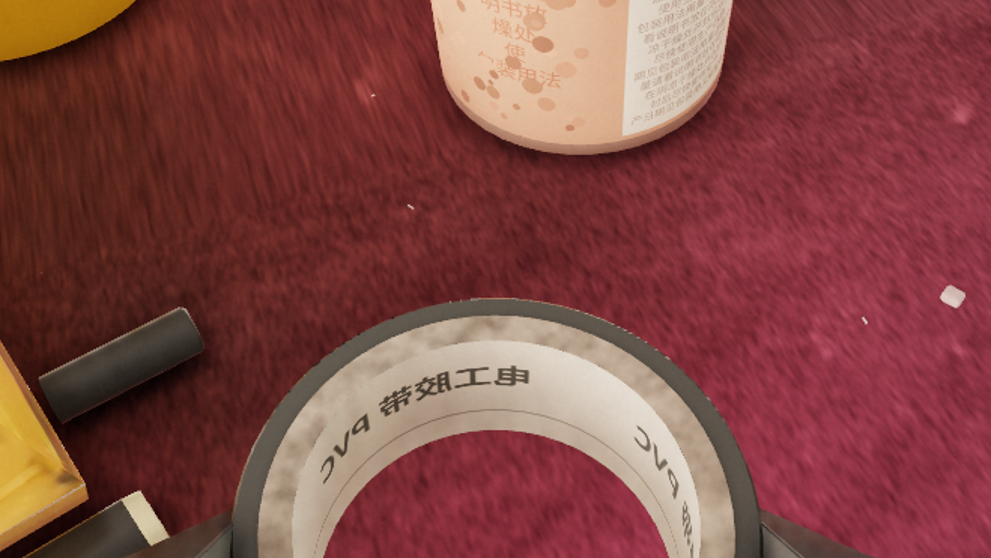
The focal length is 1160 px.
what's the forward distance to the dark cylinder from the fingertips along the tool axis
A: 1.1 inches B: 10.2 inches C: 2.3 inches D: 4.8 inches
D
How far do I shift left or right to line up with the dark cylinder?
A: left: 3.6 inches B: right: 3.6 inches
A
